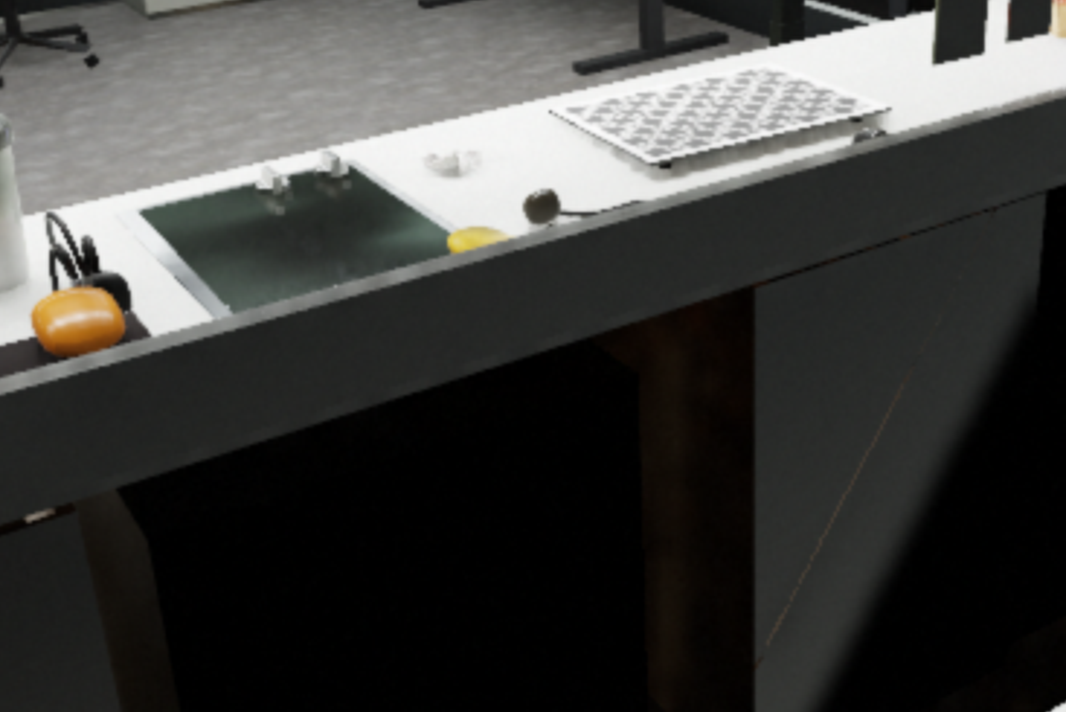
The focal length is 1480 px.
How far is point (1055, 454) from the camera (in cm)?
207.0
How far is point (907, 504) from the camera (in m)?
1.89
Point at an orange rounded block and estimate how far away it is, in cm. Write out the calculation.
Location: (91, 329)
Endpoints: (35, 335), (118, 307)
Apparent size = √((118 − 35)² + (335 − 307)²) = 88 px
True size ≈ 7.9 cm
Distance from the camera = focal length × true size ÷ apparent size = 1480 × 7.9 ÷ 88 = 132.9 cm
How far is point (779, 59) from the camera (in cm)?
230.2
